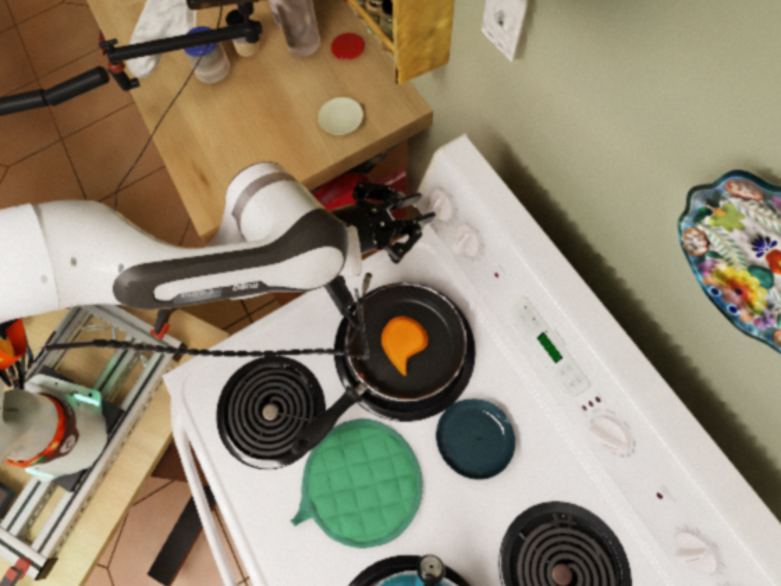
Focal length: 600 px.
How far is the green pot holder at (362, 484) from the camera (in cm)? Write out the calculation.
Real size ~ 19.5 cm
Endpoints: (342, 543), (383, 423)
Apparent size = sqrt((383 - 342)**2 + (543 - 423)**2) = 127 px
Distance from the camera = focal length * real size / apparent size = 600 * 19.5 / 127 = 92.1 cm
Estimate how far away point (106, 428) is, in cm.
117.6
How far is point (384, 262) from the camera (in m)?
1.134
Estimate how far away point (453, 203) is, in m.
0.942
